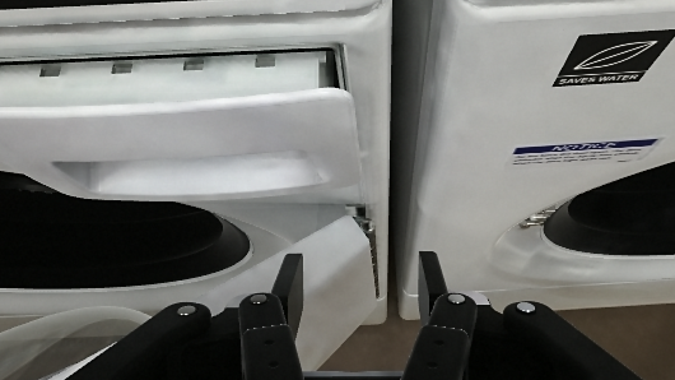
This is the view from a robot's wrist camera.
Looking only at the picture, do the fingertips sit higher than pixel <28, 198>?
No

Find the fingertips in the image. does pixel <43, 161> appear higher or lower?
Higher

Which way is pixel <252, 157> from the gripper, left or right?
Left

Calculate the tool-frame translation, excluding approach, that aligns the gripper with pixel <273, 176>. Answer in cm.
4.0 cm left, then 2.6 cm up

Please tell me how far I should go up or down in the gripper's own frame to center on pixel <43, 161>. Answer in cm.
4.2 cm up

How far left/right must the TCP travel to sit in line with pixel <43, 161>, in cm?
11.9 cm left

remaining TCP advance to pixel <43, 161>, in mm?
8 mm

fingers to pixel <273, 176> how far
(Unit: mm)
66 mm

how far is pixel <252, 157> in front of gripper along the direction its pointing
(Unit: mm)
46 mm

